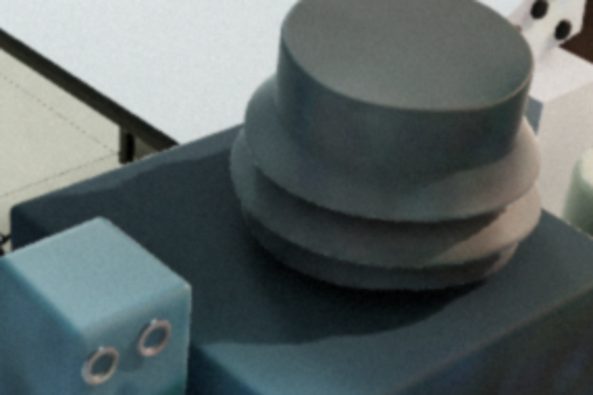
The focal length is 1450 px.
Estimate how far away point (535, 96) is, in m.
0.933
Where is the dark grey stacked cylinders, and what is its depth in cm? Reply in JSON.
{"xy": [365, 96], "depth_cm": 72.3}
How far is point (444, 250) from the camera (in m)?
0.751
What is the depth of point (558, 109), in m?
0.945
